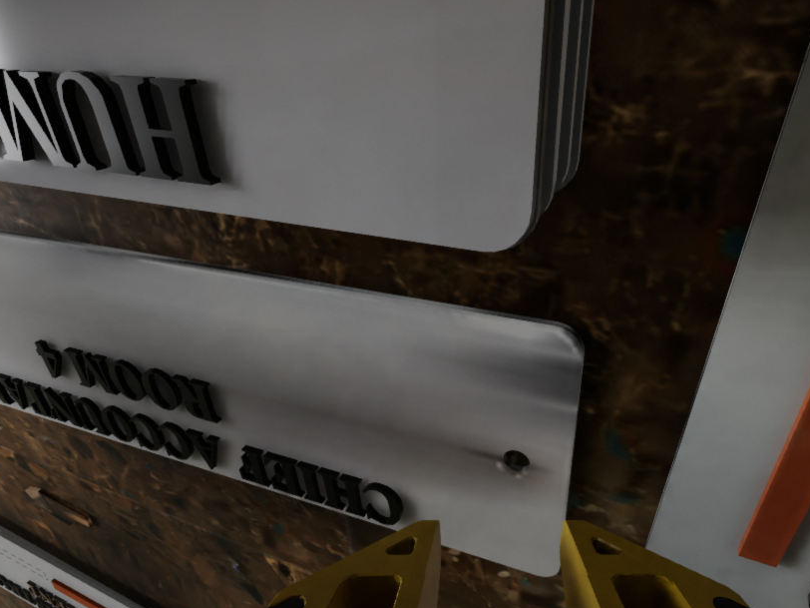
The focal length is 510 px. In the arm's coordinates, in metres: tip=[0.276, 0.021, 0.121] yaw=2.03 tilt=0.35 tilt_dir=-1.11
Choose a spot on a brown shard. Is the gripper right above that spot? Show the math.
Brown shard: at (59, 508)
Spot straight below the gripper: (560, 379)
Gap right in the picture ≈ -0.368 m
Gap up in the picture ≈ -0.211 m
Picture right, in the arm's axes = (cos(yaw), sin(yaw)) = (cos(2.03), sin(2.03)) = (-0.443, 0.896)
Picture up, in the arm's axes = (-sin(yaw), cos(yaw)) = (-0.896, -0.443)
Move = gap right × picture right + gap up × picture up = -0.368 × (-0.443, 0.896) + (-0.211) × (-0.896, -0.443) = (0.352, -0.236) m
Target = tip + move = (0.276, 0.021) + (0.352, -0.236) = (0.628, -0.215) m
Length of the move = √(0.352² + (-0.236)²) = 0.424 m
Lined up (within 0.02 m)? 0.424 ≥ 0.02, so no
